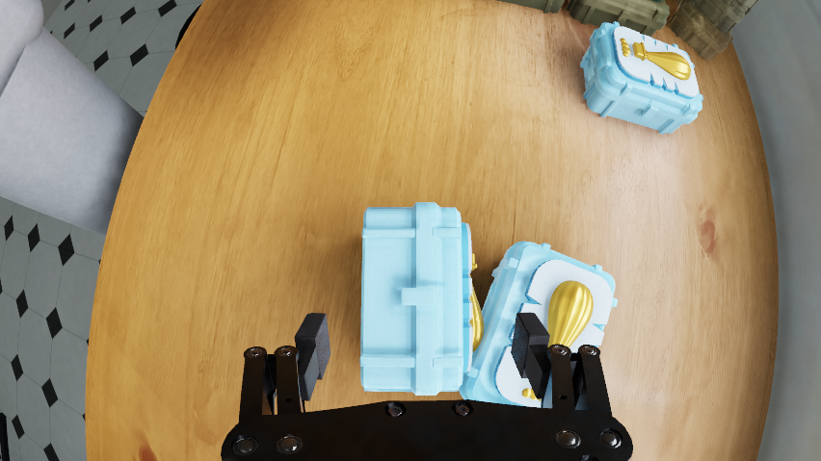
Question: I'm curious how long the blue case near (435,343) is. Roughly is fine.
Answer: Approximately 9 centimetres.

